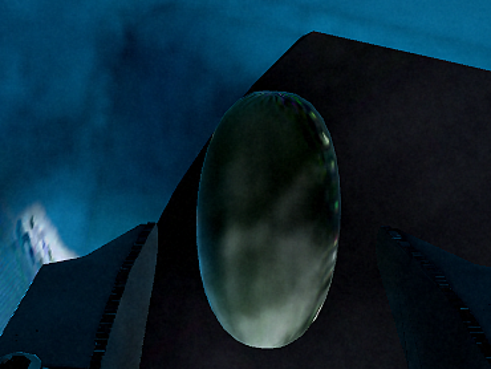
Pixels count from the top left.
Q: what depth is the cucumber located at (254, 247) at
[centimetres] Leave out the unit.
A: 12.5
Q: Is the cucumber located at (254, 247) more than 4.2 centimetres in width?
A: no
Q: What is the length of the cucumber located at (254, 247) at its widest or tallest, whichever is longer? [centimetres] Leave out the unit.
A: 5.2
